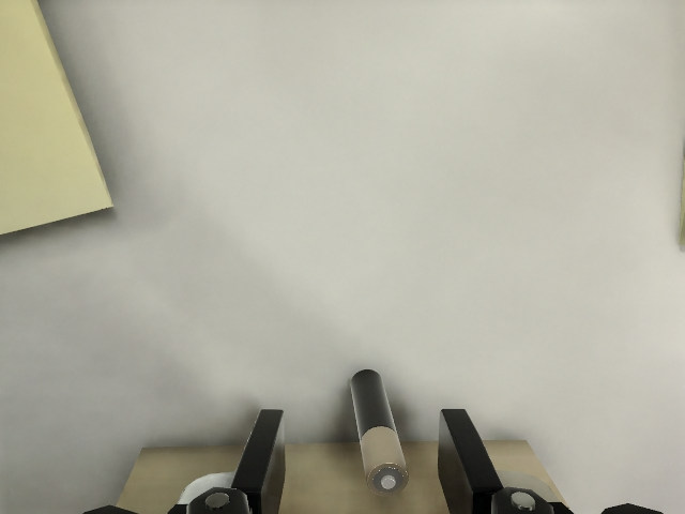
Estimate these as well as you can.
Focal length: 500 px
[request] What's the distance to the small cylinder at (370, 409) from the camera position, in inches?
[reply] 5.6 inches
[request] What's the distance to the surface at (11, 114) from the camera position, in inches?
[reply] 4.7 inches
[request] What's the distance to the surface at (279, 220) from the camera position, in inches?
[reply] 5.7 inches
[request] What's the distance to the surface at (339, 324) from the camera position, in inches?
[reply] 6.2 inches
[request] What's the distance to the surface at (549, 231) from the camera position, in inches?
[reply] 6.0 inches
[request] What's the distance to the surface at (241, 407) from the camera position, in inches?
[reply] 6.5 inches
